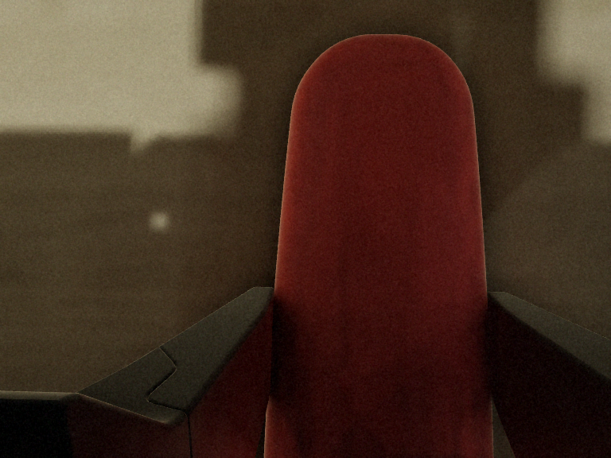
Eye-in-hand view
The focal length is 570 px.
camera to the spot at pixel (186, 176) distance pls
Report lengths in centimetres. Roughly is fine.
13
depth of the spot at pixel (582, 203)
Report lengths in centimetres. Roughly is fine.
13
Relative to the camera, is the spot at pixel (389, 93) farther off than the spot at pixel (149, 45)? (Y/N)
N.
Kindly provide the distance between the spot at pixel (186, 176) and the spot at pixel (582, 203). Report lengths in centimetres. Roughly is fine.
9
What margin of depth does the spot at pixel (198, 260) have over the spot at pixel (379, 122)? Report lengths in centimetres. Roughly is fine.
3
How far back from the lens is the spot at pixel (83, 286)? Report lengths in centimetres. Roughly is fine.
13
